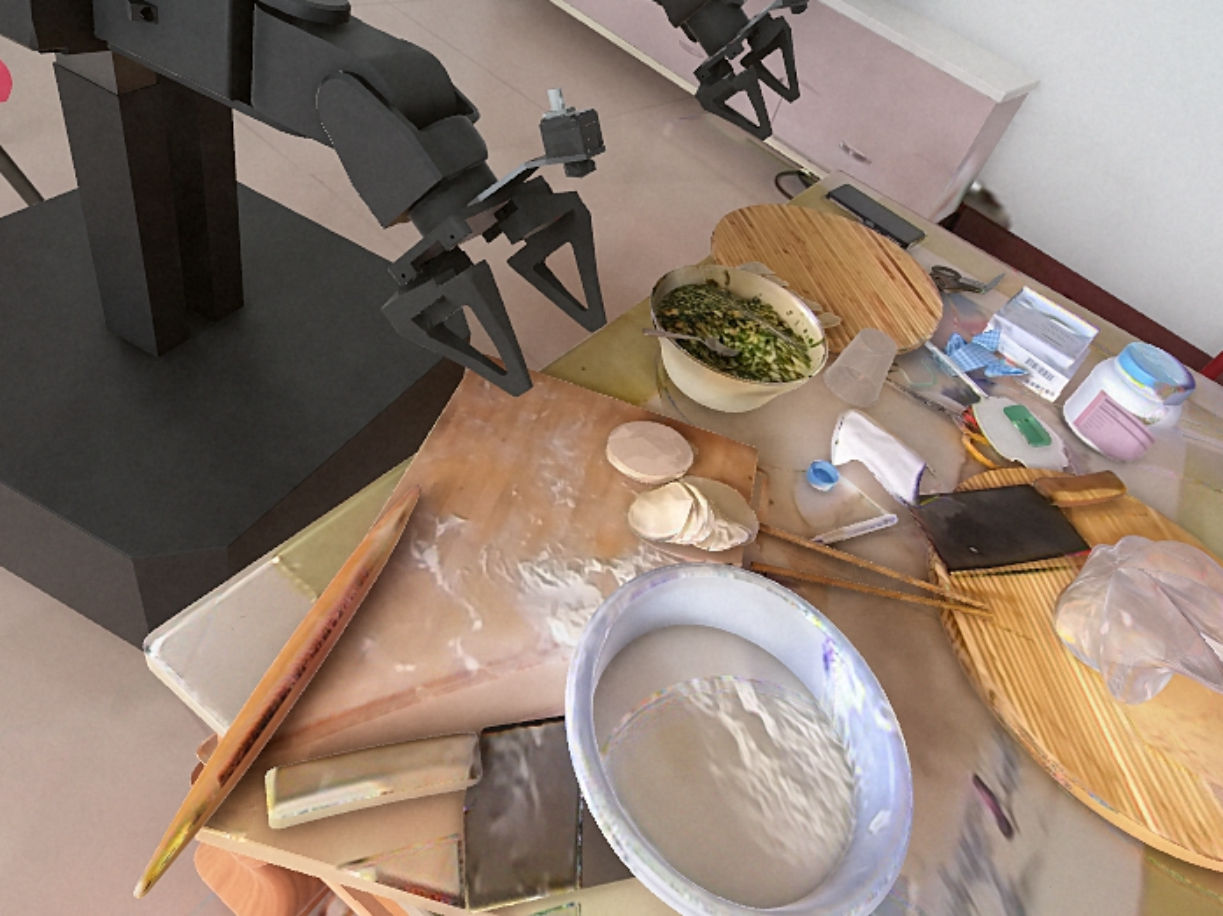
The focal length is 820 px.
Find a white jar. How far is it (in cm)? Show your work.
Location: (1097, 407)
Endpoints: (1094, 449), (1136, 390)
Apparent size = sqrt((1136 - 1094)^2 + (449 - 390)^2) = 72 px
True size: about 9.4 cm
Depth = focal length * true size / apparent size = 820 * 9.4 / 72 = 107.1 cm
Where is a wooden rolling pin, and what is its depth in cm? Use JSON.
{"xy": [225, 760], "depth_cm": 48.3}
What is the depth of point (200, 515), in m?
0.908
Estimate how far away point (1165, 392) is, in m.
1.019
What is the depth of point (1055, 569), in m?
0.864
